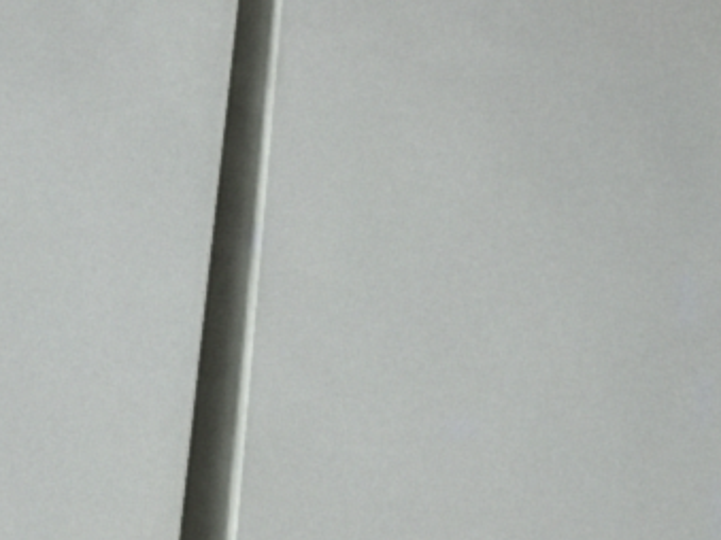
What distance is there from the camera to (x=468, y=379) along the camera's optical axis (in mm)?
259

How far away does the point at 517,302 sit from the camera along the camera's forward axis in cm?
27.7

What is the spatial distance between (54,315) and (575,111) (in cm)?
13.2

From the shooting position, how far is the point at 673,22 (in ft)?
1.203

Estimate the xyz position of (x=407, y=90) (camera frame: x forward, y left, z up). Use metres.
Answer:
(0.281, -0.007, 0.026)

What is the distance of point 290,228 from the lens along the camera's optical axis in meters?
0.244

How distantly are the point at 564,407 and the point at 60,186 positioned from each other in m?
0.087

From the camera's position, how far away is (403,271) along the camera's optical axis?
259 millimetres

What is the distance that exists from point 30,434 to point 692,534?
0.394 feet

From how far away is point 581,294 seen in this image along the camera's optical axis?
0.292 metres

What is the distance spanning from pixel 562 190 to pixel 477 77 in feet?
0.073

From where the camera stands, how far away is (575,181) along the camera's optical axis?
30.7cm

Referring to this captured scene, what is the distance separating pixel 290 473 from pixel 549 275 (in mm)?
78

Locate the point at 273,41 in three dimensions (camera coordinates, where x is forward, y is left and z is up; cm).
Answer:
(26.2, 1.2, 3.1)

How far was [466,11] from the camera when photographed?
0.306 metres

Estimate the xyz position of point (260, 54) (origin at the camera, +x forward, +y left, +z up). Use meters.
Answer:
(0.262, 0.013, 0.029)

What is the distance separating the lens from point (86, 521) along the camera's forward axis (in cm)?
20.0
